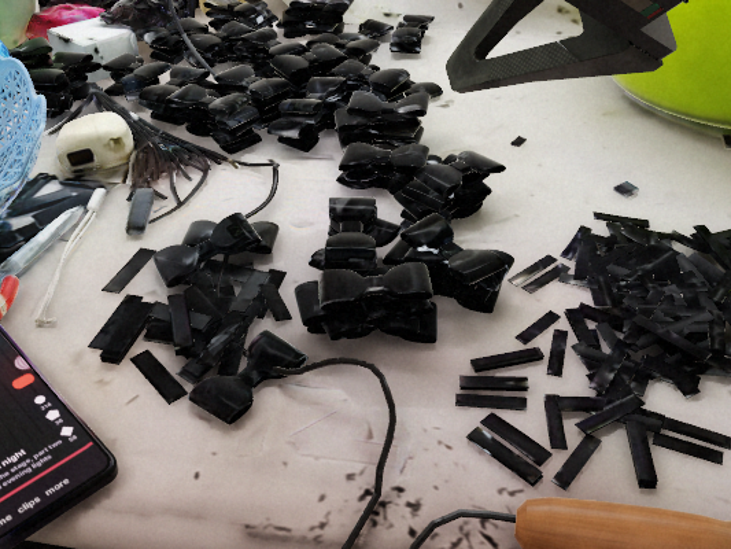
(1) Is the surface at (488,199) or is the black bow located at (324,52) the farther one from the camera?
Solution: The black bow located at (324,52)
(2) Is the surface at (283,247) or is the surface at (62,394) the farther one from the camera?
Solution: The surface at (283,247)
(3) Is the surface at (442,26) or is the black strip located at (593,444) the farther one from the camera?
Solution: The surface at (442,26)
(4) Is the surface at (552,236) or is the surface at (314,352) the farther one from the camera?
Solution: The surface at (552,236)
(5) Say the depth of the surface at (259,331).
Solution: 47.6 centimetres
